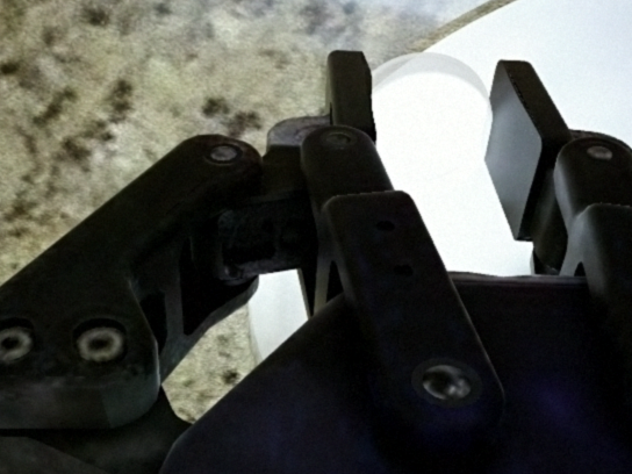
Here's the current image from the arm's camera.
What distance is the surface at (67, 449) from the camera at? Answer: Roughly 8.6 centimeters from the viewpoint.
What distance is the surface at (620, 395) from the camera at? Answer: Roughly 8.6 centimeters from the viewpoint.
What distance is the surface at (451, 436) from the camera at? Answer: Roughly 7.6 centimeters from the viewpoint.
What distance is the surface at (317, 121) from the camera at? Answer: Roughly 14.4 centimeters from the viewpoint.
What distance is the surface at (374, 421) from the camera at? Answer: Roughly 8.4 centimeters from the viewpoint.
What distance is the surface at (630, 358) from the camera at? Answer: Roughly 8.6 centimeters from the viewpoint.
